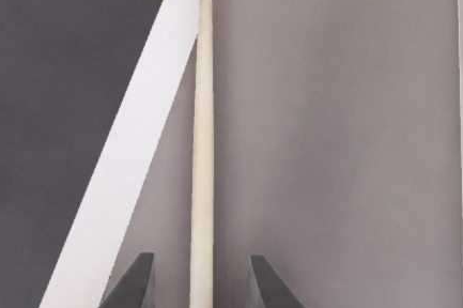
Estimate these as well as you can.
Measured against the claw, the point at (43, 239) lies left.
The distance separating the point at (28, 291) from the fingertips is 17.1in.
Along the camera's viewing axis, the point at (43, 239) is 20.3in out.
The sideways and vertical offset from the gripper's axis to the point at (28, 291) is 6.5in left and 11.5in down.
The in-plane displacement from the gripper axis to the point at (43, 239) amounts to 6.1in left and 10.3in down.
